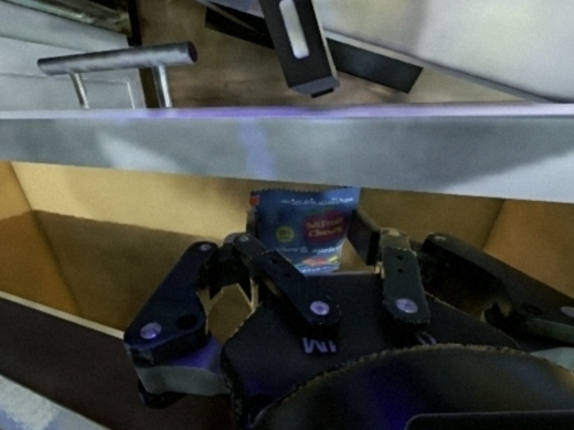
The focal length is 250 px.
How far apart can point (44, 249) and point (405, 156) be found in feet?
1.61

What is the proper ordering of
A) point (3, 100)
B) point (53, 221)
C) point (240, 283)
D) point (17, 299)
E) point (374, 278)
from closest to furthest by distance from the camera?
point (374, 278) → point (240, 283) → point (17, 299) → point (53, 221) → point (3, 100)

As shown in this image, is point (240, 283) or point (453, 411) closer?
point (453, 411)

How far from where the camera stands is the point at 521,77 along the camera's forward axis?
0.11 m

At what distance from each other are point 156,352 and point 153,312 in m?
0.01

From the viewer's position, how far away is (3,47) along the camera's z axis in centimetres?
48.4

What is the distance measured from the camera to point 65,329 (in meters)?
0.14

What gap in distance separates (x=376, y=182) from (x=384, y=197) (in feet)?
0.46

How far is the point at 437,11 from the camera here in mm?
106

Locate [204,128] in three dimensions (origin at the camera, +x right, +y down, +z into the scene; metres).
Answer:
(-0.027, -0.027, 0.078)

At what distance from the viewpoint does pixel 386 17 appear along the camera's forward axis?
110mm

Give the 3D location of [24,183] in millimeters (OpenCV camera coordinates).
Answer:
(-362, -42, 300)

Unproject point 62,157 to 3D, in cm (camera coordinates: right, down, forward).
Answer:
(-9.7, -2.5, 9.6)

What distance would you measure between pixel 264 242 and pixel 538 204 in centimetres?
15.8

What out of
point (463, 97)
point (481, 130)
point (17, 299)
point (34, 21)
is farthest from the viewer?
point (463, 97)

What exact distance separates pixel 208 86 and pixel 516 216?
1001mm

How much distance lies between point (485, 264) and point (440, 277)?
2.3 cm

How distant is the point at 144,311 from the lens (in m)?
0.07

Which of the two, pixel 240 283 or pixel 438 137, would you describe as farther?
pixel 240 283

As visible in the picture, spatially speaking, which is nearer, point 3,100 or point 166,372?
point 166,372

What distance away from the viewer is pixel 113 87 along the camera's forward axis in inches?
29.81

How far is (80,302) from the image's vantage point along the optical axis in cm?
38.7

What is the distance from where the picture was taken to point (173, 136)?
8.1 cm
